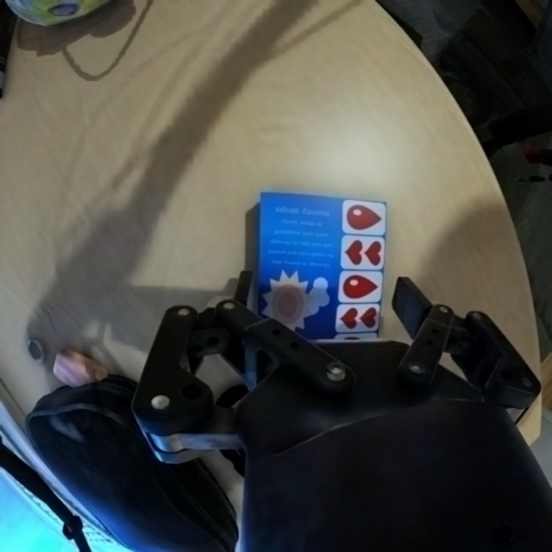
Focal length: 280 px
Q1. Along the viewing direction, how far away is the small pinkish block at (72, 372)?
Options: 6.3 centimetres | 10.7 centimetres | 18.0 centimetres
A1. 18.0 centimetres

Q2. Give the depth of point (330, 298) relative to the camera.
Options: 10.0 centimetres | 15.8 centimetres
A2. 15.8 centimetres

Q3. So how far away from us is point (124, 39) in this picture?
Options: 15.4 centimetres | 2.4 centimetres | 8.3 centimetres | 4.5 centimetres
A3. 15.4 centimetres

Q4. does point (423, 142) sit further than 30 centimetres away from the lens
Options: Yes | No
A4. No

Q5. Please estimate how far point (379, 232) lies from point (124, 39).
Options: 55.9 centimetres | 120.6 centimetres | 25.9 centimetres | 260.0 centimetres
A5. 25.9 centimetres

